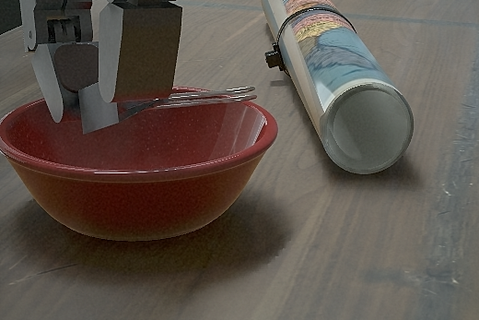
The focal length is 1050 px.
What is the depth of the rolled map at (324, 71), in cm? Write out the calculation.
Physical span ≈ 6.2 cm
Edges: (297, 92), (363, 44)
Apparent span = √((363 - 297)² + (92 - 44)²) = 82 px
Distance = focal length × physical span / apparent span = 1050 × 6.2 / 82 = 79.4 cm
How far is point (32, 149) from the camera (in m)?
0.623
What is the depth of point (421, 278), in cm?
54.7
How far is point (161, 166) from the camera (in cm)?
66.9
